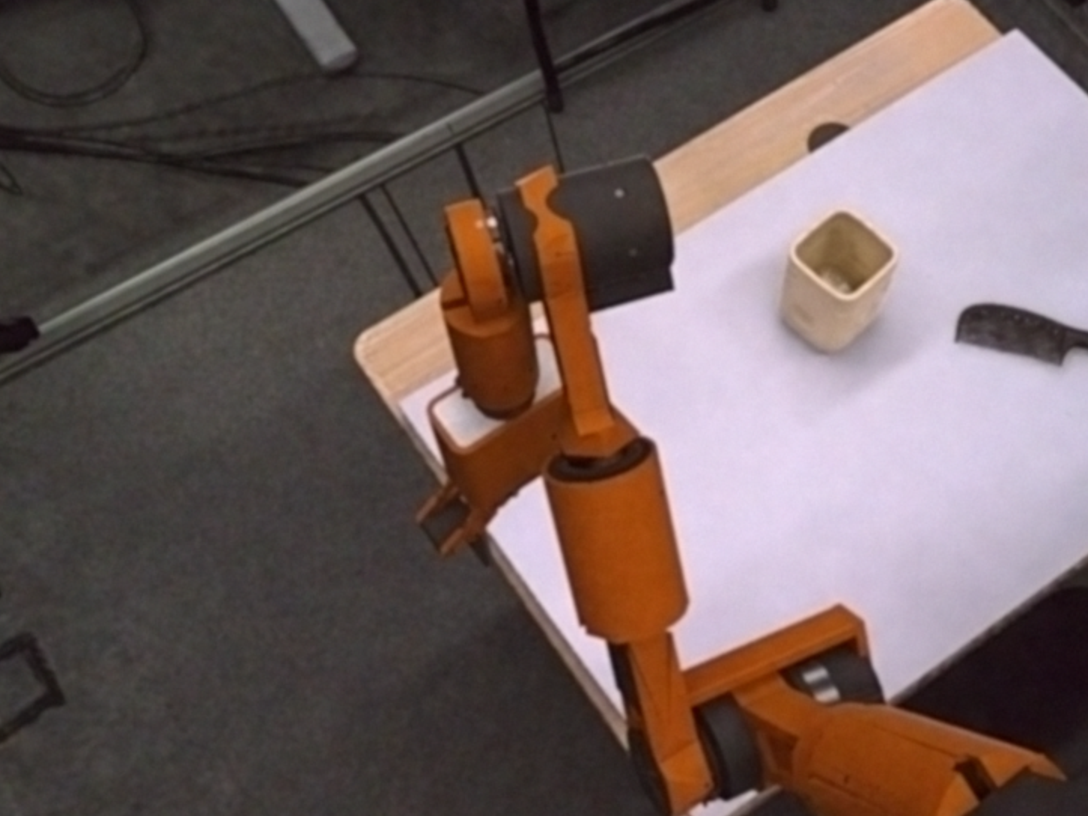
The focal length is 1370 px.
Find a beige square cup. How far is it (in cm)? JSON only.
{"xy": [825, 277], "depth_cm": 137.5}
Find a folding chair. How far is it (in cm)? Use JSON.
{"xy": [551, 82], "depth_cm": 218.5}
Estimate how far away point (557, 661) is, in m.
1.88
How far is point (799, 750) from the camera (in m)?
0.66
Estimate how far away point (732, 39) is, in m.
2.30
